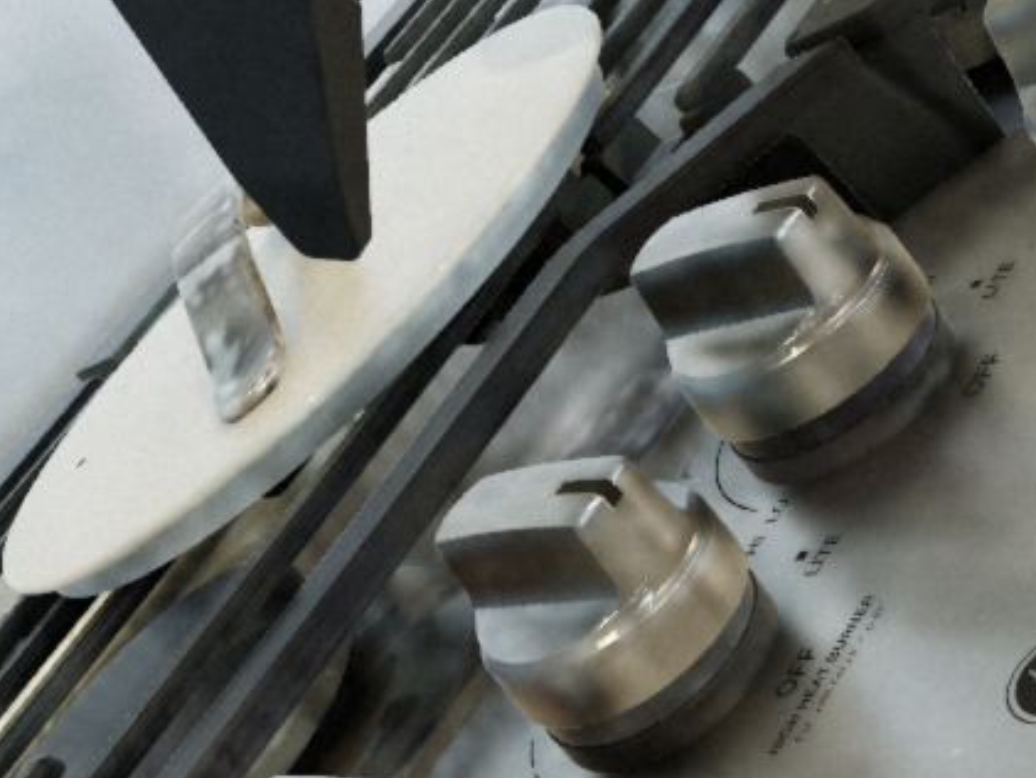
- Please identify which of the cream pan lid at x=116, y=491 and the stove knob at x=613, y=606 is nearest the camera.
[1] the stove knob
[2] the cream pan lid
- [1]
